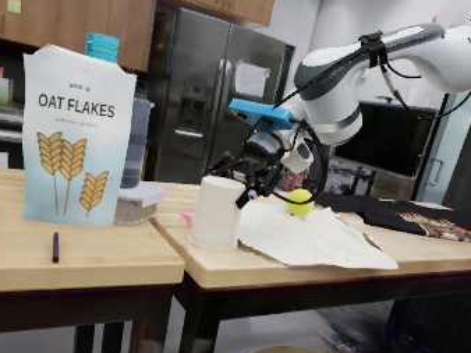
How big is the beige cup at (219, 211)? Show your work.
Real size ≈ 13.6 cm
Edge pixels: (211, 249), (227, 178)
Size in pixels = √((227 − 211)² + (249 − 178)²) = 73 px
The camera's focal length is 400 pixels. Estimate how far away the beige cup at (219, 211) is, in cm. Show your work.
Depth = focal length × real size / size in pixels = 400 × 13.6 / 73 = 74.5 cm
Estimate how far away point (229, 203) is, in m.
0.728
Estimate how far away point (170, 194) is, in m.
1.087
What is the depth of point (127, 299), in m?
0.656
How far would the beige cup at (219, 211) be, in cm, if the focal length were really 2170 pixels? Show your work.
Depth = focal length × real size / size in pixels = 2170 × 13.6 / 73 = 404.3 cm
